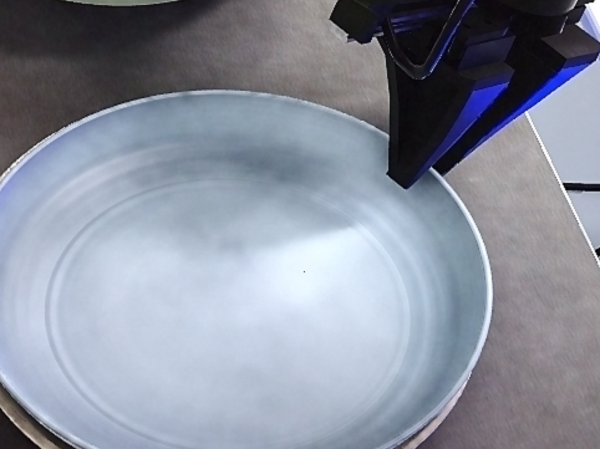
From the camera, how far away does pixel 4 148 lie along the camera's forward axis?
710 mm

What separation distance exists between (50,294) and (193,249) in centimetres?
5.9

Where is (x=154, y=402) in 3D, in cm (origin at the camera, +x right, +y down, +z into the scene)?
(-5.2, 6.4, 61.5)

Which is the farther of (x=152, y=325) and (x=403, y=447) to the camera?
(x=152, y=325)

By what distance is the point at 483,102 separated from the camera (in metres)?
0.616

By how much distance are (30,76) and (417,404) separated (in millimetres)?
241

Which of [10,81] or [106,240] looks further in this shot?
[10,81]

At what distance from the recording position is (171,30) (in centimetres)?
77.1

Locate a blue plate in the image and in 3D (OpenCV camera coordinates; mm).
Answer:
(152, 311), at (-56, 33, 644)

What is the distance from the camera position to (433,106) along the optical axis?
640mm

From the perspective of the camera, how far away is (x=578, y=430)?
0.648 metres

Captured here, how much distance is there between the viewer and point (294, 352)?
635 mm

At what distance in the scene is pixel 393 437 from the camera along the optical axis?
0.600 metres

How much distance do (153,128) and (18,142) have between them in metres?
0.061

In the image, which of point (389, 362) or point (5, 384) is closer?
point (5, 384)

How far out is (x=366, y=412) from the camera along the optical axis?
61.8 cm

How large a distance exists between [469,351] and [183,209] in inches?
5.33

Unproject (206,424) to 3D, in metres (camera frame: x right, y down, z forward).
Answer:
(-0.034, 0.072, 0.609)
